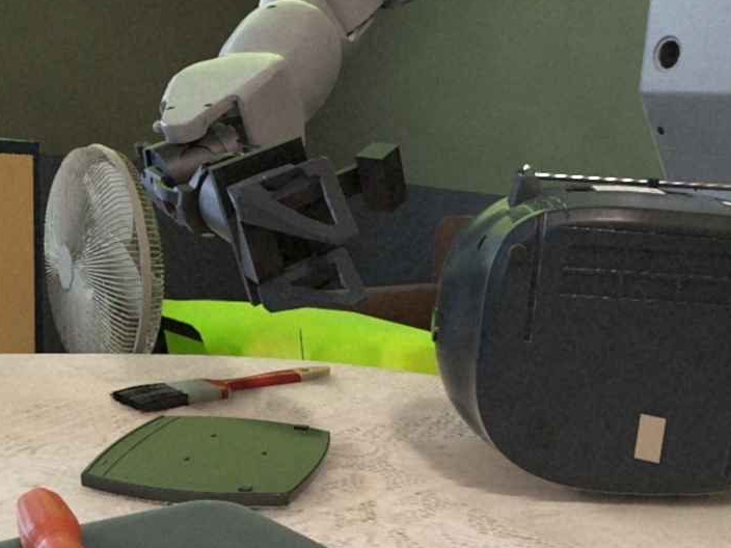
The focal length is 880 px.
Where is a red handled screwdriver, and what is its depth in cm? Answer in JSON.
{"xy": [57, 547], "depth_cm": 34.5}
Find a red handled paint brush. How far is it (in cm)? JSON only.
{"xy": [180, 394], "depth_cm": 70.2}
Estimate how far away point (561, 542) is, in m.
0.528
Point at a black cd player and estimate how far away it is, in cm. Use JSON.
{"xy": [529, 349], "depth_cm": 54.2}
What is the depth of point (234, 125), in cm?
71.5
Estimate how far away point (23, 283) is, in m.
2.022
